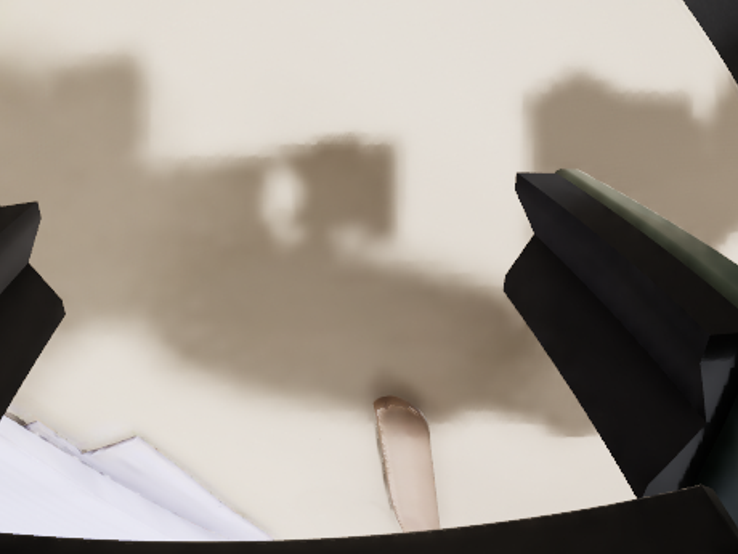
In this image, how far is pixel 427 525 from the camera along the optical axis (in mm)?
260

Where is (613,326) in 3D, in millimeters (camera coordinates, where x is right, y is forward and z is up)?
(32, 67, -6)

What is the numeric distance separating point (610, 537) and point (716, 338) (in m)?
0.029

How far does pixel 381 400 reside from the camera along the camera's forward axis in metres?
0.225

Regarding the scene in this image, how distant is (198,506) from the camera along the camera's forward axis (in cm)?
24.0

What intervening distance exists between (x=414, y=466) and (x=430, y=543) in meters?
0.228

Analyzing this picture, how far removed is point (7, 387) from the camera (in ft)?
0.207

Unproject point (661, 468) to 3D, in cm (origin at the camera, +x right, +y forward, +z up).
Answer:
(3.2, 5.1, -1.9)

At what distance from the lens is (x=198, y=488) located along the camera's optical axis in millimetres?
235

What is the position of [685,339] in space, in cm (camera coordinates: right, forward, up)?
(3.0, 4.7, -0.5)

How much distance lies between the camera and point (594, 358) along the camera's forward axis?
0.068m

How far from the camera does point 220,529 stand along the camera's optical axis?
0.818 ft

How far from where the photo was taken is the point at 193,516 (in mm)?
243

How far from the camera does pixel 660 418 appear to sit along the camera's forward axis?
5.4 cm

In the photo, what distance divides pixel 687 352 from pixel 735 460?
1.3cm

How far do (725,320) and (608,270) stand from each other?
1.7 centimetres
